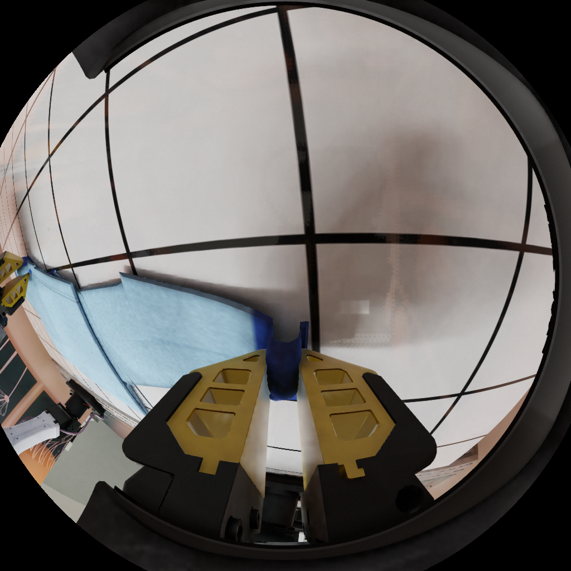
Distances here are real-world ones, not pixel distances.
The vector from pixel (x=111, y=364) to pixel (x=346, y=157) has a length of 0.260 m.
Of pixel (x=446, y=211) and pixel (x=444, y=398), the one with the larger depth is pixel (x=444, y=398).
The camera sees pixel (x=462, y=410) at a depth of 0.106 m.
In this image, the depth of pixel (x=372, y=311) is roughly 0.086 m.
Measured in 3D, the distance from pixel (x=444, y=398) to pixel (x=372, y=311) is 0.095 m.
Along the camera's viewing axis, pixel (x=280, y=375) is 0.071 m out.
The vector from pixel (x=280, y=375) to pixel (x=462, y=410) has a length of 0.153 m.
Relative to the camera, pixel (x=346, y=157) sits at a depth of 0.062 m.
